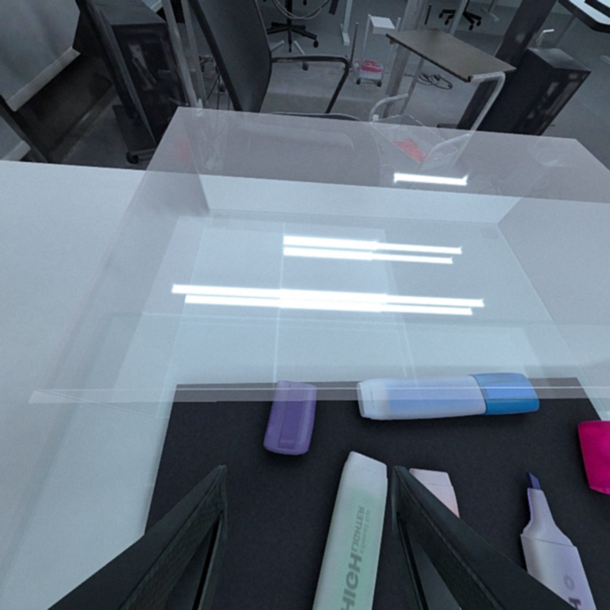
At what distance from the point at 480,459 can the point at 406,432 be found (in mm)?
47

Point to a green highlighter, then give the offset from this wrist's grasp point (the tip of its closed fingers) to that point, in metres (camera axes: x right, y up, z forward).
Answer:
(354, 535), offset (0.023, -0.050, 0.034)

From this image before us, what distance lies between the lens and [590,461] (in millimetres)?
151

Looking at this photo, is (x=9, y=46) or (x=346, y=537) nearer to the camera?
(x=346, y=537)

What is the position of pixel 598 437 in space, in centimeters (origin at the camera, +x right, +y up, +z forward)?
(18.0, -8.1, 15.1)

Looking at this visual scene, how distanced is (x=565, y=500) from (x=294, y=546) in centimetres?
16.1

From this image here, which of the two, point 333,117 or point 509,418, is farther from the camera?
point 333,117

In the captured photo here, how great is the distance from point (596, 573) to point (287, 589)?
0.16m

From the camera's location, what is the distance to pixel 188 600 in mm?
64

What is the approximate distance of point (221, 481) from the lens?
80 mm

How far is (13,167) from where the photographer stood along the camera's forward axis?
0.27m

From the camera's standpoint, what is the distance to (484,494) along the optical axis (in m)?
0.14

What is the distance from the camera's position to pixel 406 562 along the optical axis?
70 millimetres

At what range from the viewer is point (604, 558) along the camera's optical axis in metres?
0.13

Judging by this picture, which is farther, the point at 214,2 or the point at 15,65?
the point at 15,65

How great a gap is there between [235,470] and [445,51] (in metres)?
1.42

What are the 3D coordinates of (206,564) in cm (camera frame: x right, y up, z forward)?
(-2.8, -7.5, 7.1)

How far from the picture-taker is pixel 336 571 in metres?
0.11

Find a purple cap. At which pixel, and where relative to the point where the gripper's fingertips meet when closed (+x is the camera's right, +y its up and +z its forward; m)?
[292,440], offset (-0.008, -0.012, 0.049)
